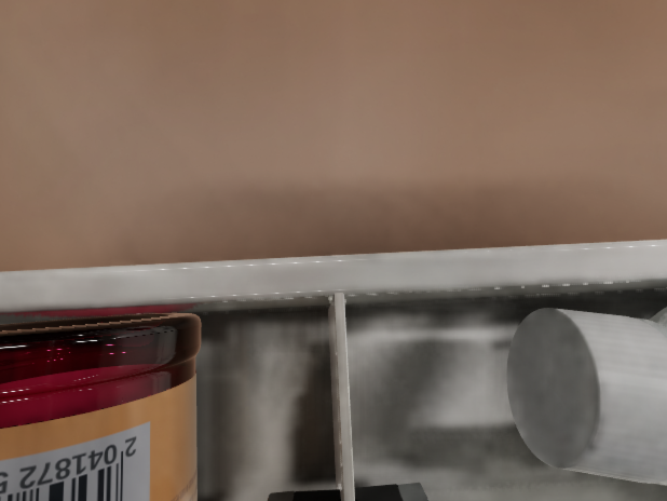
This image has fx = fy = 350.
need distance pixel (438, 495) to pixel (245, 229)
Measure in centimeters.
Estimated: 9.2cm.

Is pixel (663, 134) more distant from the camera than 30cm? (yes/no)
no

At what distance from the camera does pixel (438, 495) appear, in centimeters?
The depth is 8.5cm.

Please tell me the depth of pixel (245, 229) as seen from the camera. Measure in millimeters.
I'd estimate 120mm.

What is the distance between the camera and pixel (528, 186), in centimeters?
It's 12.3cm away.

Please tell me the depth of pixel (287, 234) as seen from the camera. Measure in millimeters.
About 120mm.

